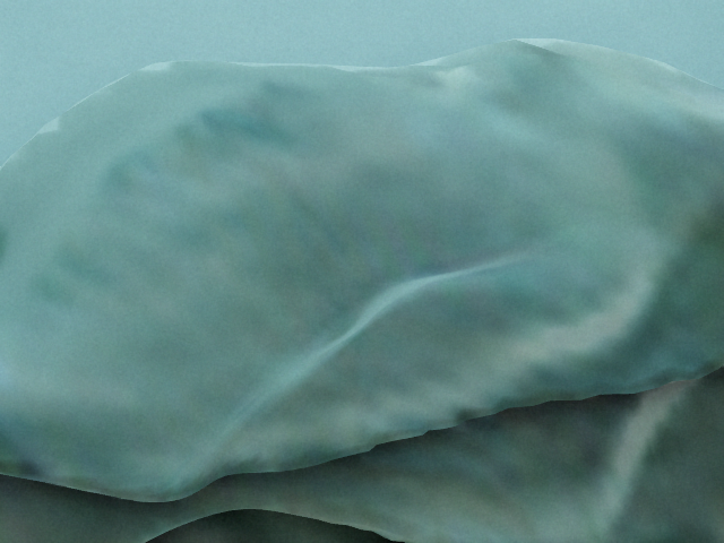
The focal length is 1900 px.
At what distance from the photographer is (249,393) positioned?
383mm

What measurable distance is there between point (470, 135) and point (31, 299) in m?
0.100

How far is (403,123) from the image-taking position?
406 millimetres

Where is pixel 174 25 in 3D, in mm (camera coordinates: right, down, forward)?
(-50, -65, 504)

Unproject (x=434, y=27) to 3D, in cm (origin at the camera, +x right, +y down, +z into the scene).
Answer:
(1.9, -6.5, 50.4)

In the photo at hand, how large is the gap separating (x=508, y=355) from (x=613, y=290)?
0.083 feet

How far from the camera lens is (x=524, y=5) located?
507 millimetres

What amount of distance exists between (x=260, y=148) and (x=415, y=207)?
35 mm

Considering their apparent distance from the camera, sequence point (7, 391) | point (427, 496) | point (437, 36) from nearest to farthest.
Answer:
1. point (7, 391)
2. point (427, 496)
3. point (437, 36)

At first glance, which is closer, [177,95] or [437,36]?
[177,95]

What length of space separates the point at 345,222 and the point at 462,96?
0.040m

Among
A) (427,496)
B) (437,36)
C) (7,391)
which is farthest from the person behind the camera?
(437,36)

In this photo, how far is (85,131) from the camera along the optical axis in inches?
16.08

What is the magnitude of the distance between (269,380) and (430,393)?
0.033 metres

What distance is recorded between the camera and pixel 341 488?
0.391m

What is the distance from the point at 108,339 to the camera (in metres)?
0.376

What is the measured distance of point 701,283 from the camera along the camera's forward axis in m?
0.389

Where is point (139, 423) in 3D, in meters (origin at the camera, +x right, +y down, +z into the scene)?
(-0.044, 0.030, 0.374)

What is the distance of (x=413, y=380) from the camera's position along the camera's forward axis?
0.389 m

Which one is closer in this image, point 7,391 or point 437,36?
point 7,391

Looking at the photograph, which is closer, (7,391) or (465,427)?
(7,391)

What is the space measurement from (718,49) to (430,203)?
0.441 feet

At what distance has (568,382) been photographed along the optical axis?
1.273 ft
